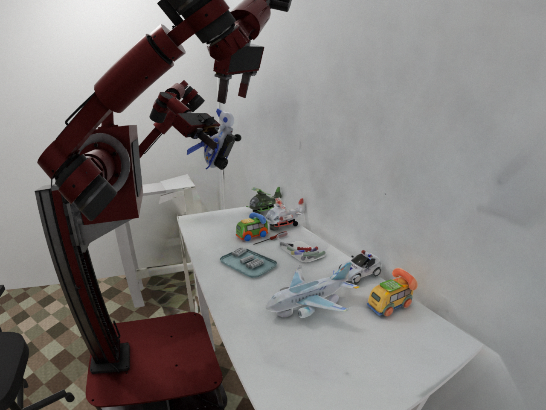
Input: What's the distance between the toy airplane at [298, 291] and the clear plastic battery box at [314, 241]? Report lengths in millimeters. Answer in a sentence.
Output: It comes to 373 mm.
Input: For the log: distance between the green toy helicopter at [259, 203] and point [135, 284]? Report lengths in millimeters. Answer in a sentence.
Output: My estimate is 1235 mm.
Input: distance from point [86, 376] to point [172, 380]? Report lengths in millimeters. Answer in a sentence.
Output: It comes to 781 mm.
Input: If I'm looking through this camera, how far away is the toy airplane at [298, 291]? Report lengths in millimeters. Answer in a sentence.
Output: It's 629 mm away.
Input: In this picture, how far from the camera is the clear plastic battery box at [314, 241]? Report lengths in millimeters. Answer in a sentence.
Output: The depth is 985 mm.
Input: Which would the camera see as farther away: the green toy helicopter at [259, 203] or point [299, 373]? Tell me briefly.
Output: The green toy helicopter at [259, 203], by depth.
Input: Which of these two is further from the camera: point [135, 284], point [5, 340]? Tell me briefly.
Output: point [135, 284]
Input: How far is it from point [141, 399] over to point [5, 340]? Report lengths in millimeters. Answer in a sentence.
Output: My estimate is 744 mm.
